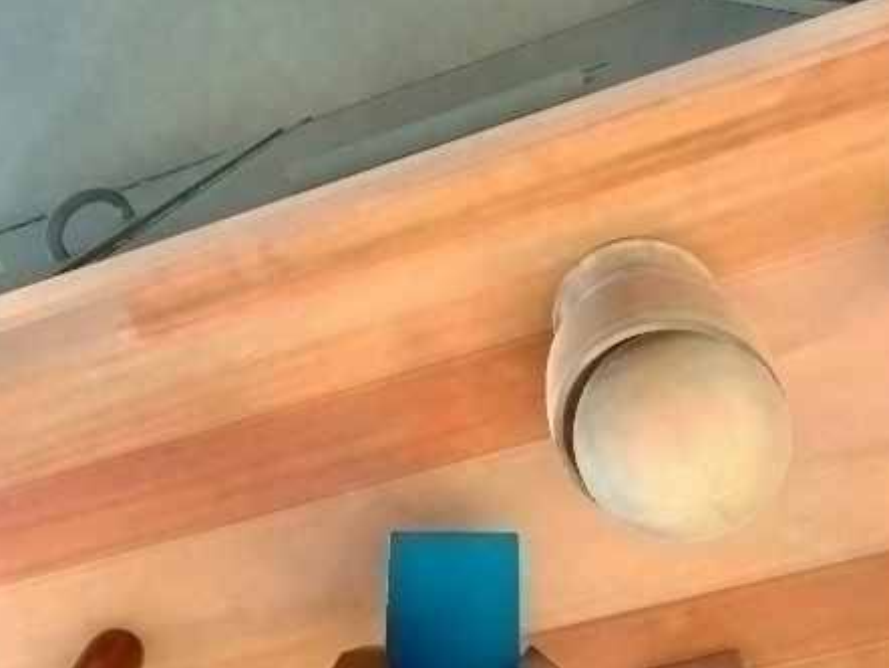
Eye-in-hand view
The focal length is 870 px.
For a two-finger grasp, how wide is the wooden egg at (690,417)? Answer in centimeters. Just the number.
3.9
